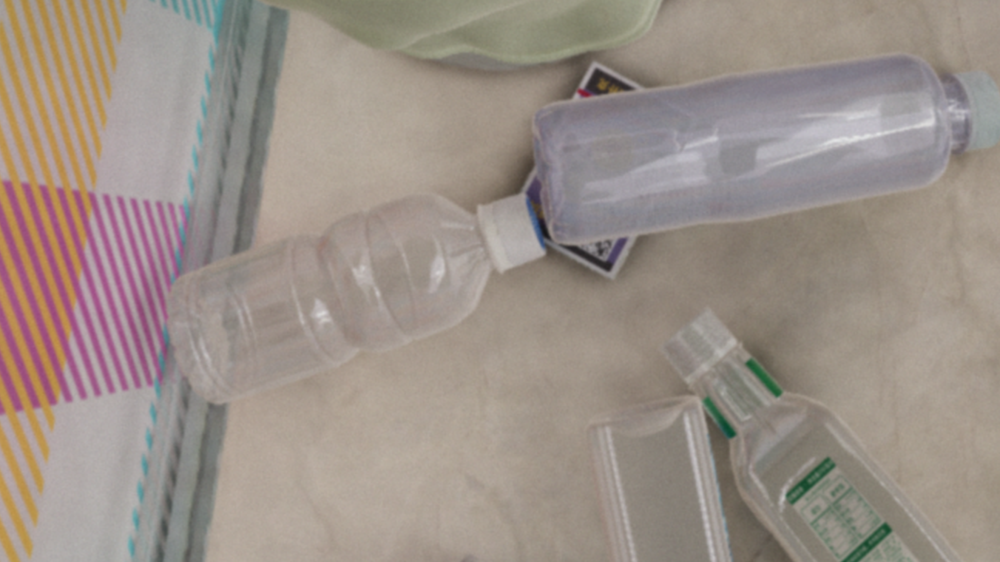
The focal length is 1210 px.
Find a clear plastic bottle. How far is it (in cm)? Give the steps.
Position in the image: (773, 468)
Endpoints: (773, 535), (870, 453)
Apparent span = sqrt((870 - 773)^2 + (535 - 453)^2) = 127 px
Actual span: about 5.4 cm
Depth = focal length * actual span / apparent span = 1210 * 5.4 / 127 = 51.4 cm
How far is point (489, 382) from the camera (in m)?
0.574
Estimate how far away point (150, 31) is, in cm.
54.1
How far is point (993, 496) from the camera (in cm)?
57.1
